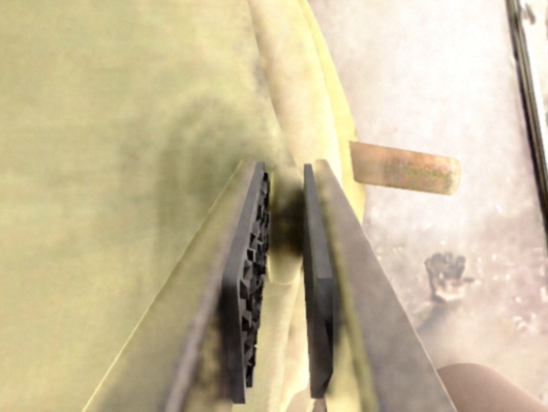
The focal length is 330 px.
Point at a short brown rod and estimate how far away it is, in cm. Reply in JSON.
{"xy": [445, 170], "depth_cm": 19.1}
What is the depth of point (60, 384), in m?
0.081
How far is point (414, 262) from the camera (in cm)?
101.7
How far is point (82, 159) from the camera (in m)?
0.082
